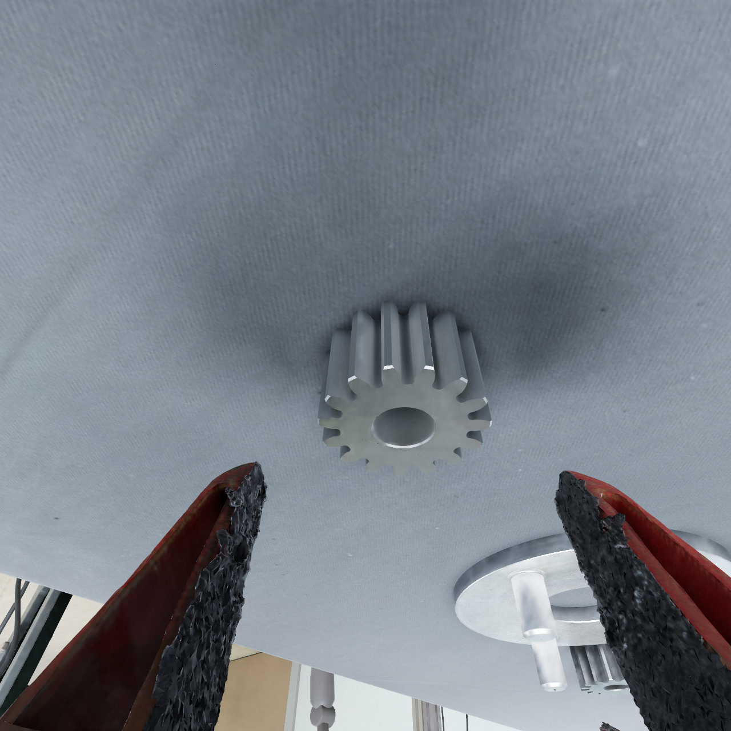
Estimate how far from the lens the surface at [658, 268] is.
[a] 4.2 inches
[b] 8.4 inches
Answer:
a
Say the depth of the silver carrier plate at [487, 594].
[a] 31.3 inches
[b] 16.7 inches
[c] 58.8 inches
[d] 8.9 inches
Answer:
d
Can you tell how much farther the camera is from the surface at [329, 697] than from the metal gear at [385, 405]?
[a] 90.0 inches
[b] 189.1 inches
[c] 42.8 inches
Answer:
c
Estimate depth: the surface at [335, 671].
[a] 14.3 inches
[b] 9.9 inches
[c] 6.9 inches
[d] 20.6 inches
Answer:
a
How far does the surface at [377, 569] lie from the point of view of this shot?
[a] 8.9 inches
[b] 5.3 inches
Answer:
a
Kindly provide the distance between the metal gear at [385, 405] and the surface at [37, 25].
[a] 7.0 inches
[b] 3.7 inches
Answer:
b
